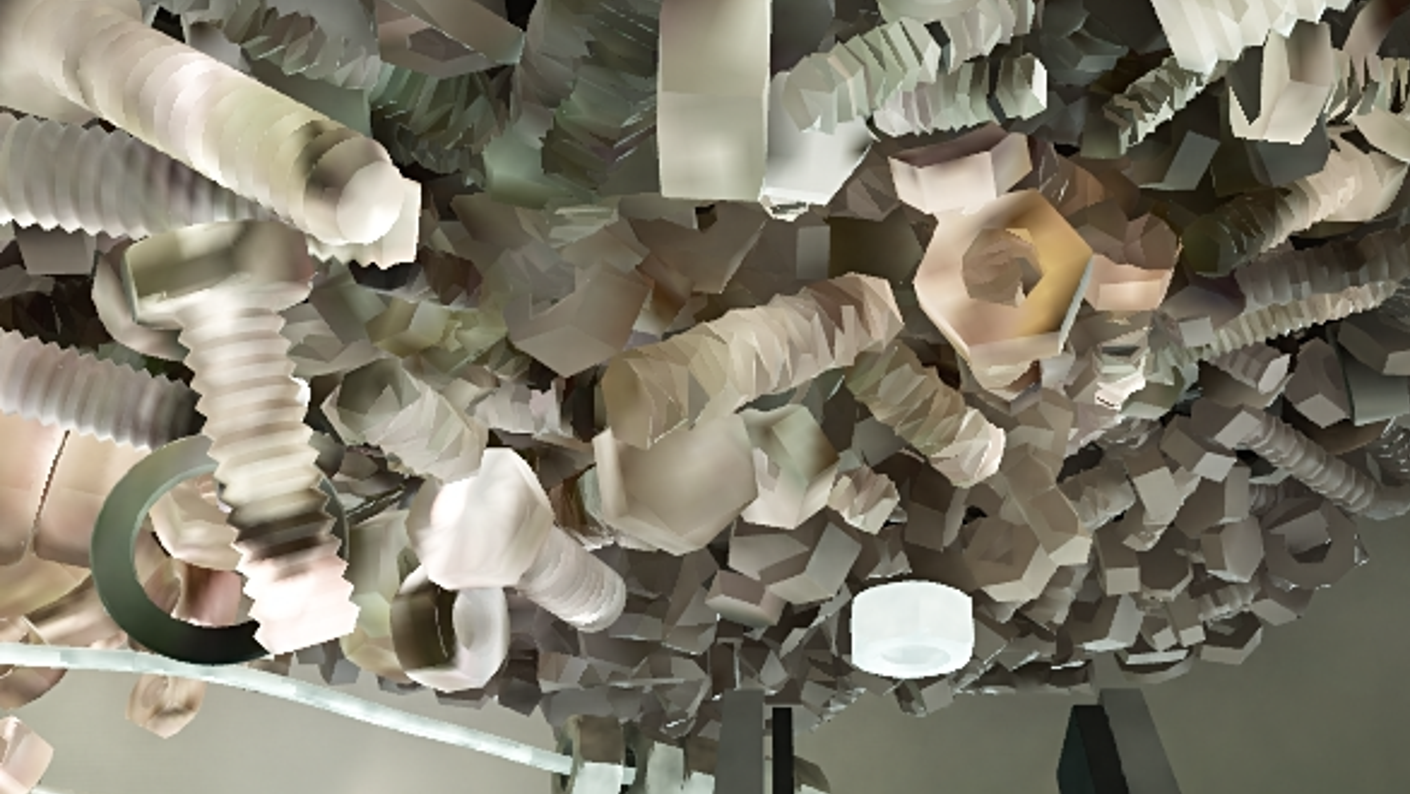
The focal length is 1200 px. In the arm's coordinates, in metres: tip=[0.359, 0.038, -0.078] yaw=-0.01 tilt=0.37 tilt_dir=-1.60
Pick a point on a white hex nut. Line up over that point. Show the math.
White hex nut: at (915, 617)
Going straight down, the gripper lands at: (922, 642)
Error right in the image ≈ -0.001 m
Error up in the image ≈ 0.002 m
Image right, in the arm's axes = (cos(yaw), sin(yaw)) = (cos(-0.01), sin(-0.01)) = (1.000, -0.010)
Image up, in the arm's axes = (-sin(yaw), cos(yaw)) = (0.010, 1.000)
Move = error right × image right + error up × image up = -0.001 × (1.000, -0.010) + 0.002 × (0.010, 1.000) = (-0.001, 0.002) m
Target = tip + move = (0.359, 0.038) + (-0.001, 0.002) = (0.358, 0.040) m
Distance to move = √((-0.001)² + 0.002²) = 0.002 m
Lined up before the move (within 0.02 m)? 0.002 < 0.02, so yes
